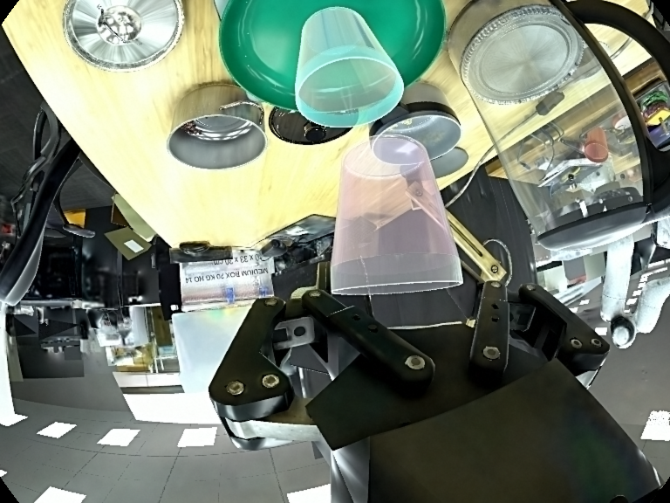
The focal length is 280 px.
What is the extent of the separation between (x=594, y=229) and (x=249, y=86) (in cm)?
30.4

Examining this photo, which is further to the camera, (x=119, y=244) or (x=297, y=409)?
(x=119, y=244)

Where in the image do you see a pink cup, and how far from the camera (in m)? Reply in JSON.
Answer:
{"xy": [399, 206], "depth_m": 0.127}

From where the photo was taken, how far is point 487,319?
3.38 inches

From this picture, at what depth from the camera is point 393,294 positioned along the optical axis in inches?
53.27

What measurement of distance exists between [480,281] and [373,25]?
0.217 metres

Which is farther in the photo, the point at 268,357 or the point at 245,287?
the point at 245,287

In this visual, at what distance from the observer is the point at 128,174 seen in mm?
370

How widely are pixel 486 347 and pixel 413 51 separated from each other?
258mm

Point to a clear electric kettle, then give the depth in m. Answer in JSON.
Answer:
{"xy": [531, 79], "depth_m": 0.143}

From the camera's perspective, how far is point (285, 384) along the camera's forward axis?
0.228 feet

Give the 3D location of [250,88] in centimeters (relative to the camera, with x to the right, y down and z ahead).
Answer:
(-7.8, -15.1, 21.9)

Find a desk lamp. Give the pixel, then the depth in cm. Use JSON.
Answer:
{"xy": [492, 268], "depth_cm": 45.7}

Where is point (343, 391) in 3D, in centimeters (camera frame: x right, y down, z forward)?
(0.2, 3.9, 7.1)

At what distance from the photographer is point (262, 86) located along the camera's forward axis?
22.9cm

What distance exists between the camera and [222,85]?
0.794 ft

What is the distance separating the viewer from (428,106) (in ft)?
0.899

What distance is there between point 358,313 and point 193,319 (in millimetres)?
1197

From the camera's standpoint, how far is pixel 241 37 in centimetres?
17.2

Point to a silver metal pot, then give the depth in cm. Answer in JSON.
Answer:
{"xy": [226, 144], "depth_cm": 34.7}

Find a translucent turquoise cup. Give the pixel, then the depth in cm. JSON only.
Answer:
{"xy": [341, 80], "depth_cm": 20.8}

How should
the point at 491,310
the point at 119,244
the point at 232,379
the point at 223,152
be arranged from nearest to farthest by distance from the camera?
the point at 232,379, the point at 491,310, the point at 223,152, the point at 119,244
